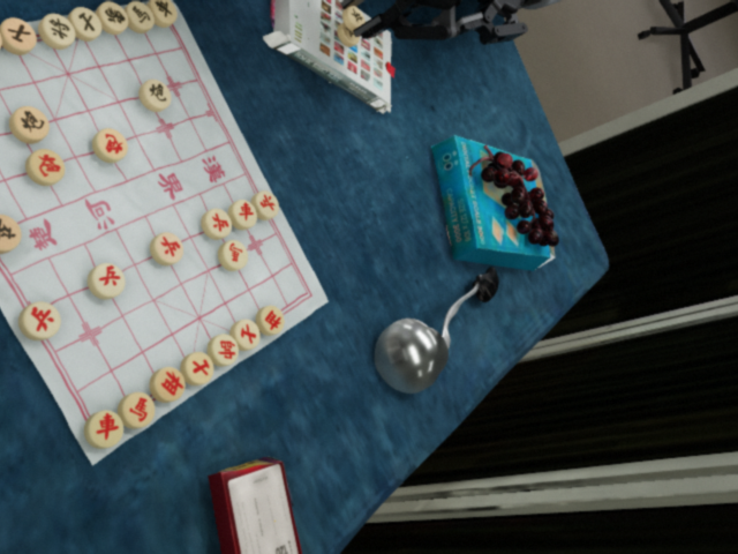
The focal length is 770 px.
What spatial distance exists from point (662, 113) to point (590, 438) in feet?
2.950

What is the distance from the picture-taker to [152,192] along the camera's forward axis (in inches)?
23.96

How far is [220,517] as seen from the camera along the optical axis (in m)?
0.571

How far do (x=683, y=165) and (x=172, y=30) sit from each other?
3.281 ft

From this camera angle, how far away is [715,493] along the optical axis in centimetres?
57.3

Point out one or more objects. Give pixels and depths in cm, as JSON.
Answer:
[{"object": "silver ladle", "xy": [407, 347], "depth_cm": 73.1}, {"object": "red box", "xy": [253, 492], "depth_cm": 58.3}]

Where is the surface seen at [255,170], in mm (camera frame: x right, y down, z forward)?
(-101, -95, 693)

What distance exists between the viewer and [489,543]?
2.253ft

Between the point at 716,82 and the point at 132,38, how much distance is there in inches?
45.36

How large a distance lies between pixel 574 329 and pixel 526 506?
63.6cm

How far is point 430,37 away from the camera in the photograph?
729mm

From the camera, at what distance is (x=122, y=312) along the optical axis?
0.565m

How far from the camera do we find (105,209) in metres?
0.575

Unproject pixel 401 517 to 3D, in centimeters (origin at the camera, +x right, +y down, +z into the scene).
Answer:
(3.3, 24.5, 78.9)

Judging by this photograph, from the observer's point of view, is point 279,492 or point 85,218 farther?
point 279,492

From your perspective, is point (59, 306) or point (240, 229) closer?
point (59, 306)

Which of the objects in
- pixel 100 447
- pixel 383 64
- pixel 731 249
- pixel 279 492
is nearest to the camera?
pixel 100 447

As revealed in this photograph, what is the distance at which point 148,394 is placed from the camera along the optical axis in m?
0.563
